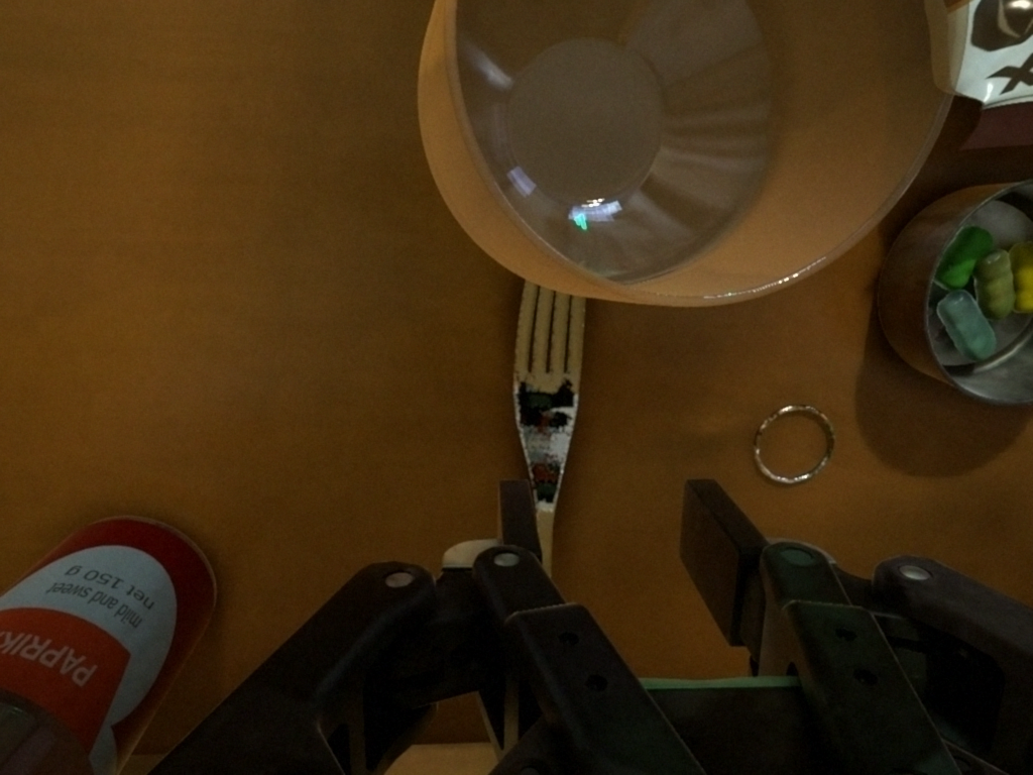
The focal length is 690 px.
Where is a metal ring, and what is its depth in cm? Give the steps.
Location: (807, 408)
Edge pixels: (756, 462), (831, 424)
Span in pixels = sqrt((831 - 756)^2 + (462 - 424)^2) = 84 px
True span: about 2.8 cm
Depth = focal length * true span / span in pixels = 690 * 2.8 / 84 = 23.0 cm
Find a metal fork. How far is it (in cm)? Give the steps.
Location: (543, 392)
Edge pixels: (517, 427), (572, 431)
Span in pixels = sqrt((572 - 517)^2 + (431 - 427)^2) = 55 px
True span: about 1.8 cm
Depth = focal length * true span / span in pixels = 690 * 1.8 / 55 = 22.6 cm
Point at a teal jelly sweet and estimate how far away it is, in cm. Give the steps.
Location: (974, 340)
Edge pixels: (948, 294), (986, 358)
Span in pixels = sqrt((986 - 948)^2 + (358 - 294)^2) = 74 px
True span: about 2.4 cm
Depth = focal length * true span / span in pixels = 690 * 2.4 / 74 = 22.4 cm
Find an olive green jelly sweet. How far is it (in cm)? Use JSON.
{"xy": [991, 266], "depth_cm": 21.4}
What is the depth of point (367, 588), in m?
0.111
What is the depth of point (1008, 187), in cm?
19.2
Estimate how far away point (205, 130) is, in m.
0.200
